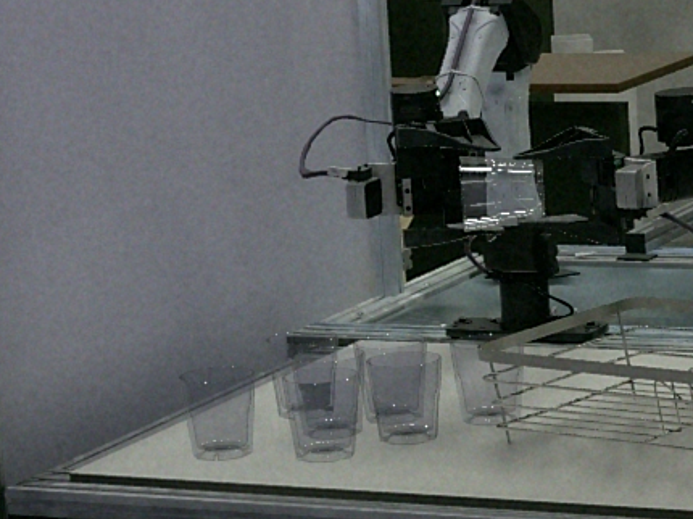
the spot at x=290, y=124 or the clear cup at x=508, y=202 nearer camera:
the clear cup at x=508, y=202
distance from the clear cup at x=508, y=202 to the spot at x=240, y=258:
0.63 metres
closest to lens, the spot at x=663, y=132 or the spot at x=276, y=278:
the spot at x=663, y=132
